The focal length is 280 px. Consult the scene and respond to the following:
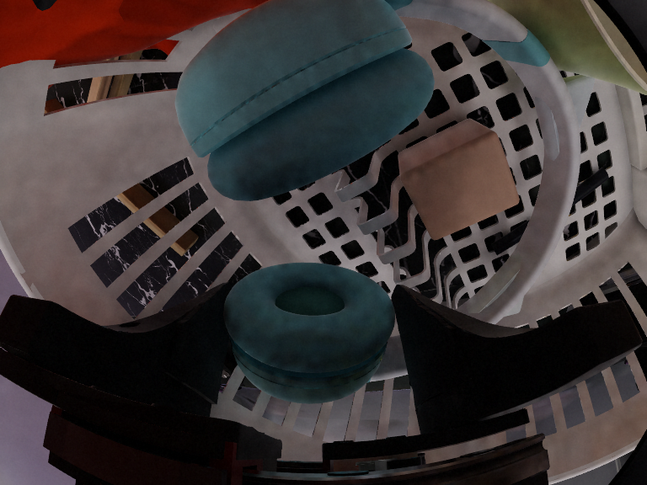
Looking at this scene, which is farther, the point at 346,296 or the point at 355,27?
the point at 346,296

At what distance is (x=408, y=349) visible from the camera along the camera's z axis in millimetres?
123

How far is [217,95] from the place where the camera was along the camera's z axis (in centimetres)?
5.0

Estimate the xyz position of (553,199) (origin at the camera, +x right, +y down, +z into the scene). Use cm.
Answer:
(12.3, -2.3, 11.6)

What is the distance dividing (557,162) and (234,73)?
148 millimetres

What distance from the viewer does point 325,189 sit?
0.636 feet

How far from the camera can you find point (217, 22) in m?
0.102

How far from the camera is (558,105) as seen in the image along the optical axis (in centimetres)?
7.9

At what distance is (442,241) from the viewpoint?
206mm

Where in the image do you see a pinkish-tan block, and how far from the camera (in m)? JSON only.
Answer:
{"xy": [462, 161], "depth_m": 0.118}

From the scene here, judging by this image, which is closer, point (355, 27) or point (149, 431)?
point (149, 431)

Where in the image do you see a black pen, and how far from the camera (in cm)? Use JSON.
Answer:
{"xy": [585, 185], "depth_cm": 13.6}

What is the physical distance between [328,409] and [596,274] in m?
0.243

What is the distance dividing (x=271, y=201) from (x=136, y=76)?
170 millimetres

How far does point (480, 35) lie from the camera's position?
0.076 metres

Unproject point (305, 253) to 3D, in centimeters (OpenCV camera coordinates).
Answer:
(-1.5, 0.8, 22.8)

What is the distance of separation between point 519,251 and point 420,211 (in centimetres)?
7.3

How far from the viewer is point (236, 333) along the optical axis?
100 mm

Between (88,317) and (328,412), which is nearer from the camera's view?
(88,317)
